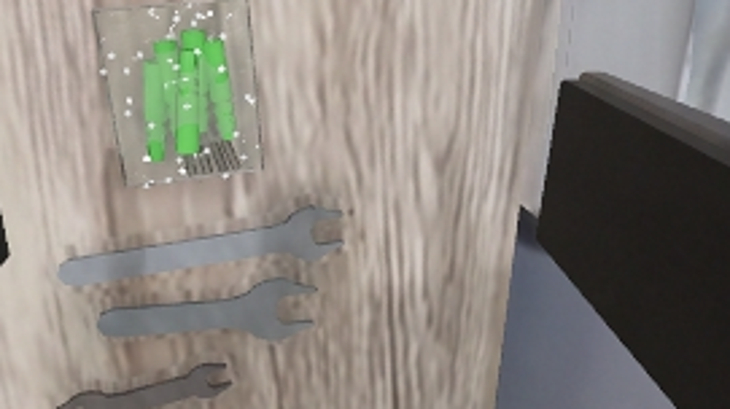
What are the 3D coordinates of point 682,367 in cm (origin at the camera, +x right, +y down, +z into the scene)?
(3.3, 1.7, 6.9)

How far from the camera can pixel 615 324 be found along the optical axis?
81 mm

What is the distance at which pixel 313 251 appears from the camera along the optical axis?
0.19 meters

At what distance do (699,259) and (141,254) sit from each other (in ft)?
0.48

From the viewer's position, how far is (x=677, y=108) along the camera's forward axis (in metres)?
0.07

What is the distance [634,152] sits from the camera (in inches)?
2.93

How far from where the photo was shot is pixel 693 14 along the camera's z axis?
0.607 feet

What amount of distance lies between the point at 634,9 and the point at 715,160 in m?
0.12

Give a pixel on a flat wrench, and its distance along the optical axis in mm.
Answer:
[197,318], 186 mm

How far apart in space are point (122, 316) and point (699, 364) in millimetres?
159

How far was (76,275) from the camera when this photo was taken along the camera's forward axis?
0.17m

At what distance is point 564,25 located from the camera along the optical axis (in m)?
0.17

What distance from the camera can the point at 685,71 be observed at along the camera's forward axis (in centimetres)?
18.8

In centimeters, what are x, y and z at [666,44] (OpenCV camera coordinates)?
(8.4, -4.7, 17.4)
